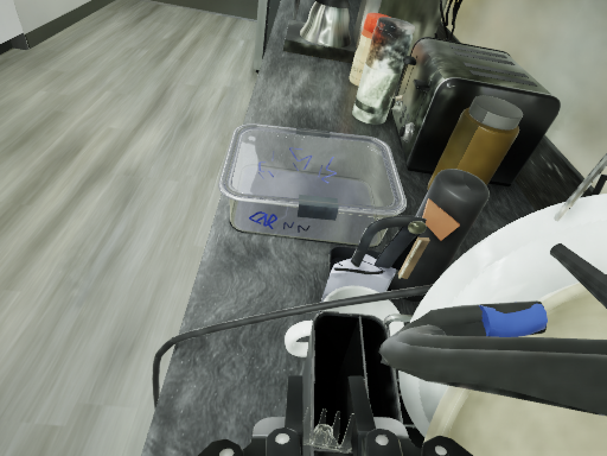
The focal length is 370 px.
[INFO] closer one (the thin rod at 585,187, the utensil at 319,439): The utensil
[INFO] depth to the clear plastic box at 312,177: 56 cm
[INFO] shallower of the shiny silver container at 326,21 and pixel 407,168: Pixel 407,168
[INFO] the utensil at 319,439 distance from the jar at 368,99: 80 cm
[INFO] the jar at 368,99 z-depth: 86 cm
[INFO] direct distance the shiny silver container at 326,21–pixel 473,308: 120 cm
